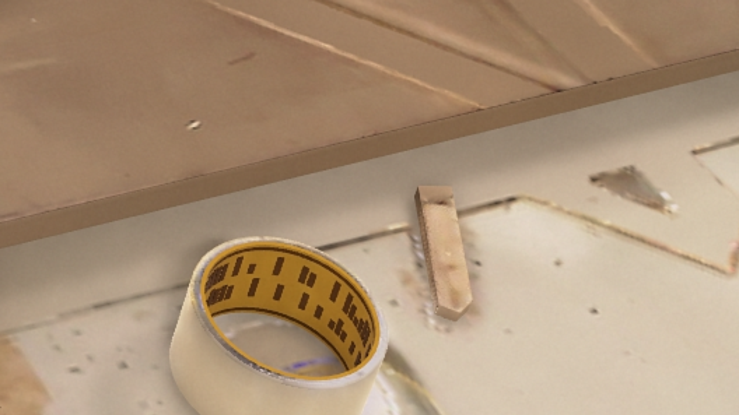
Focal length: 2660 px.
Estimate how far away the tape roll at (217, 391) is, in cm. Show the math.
True size ≈ 8.8 cm
Edge pixels: (180, 311), (376, 376)
Apparent size = √((376 - 180)² + (376 - 311)²) = 206 px
Depth = focal length × true size / apparent size = 2660 × 8.8 / 206 = 113.6 cm
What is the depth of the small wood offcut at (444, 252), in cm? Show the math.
True size ≈ 1.9 cm
Edge pixels: (424, 256), (463, 249)
Apparent size = √((463 - 424)² + (256 - 249)²) = 40 px
Depth = focal length × true size / apparent size = 2660 × 1.9 / 40 = 126.3 cm
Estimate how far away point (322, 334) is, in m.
1.19
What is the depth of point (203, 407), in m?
1.13
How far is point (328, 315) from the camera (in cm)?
118.2
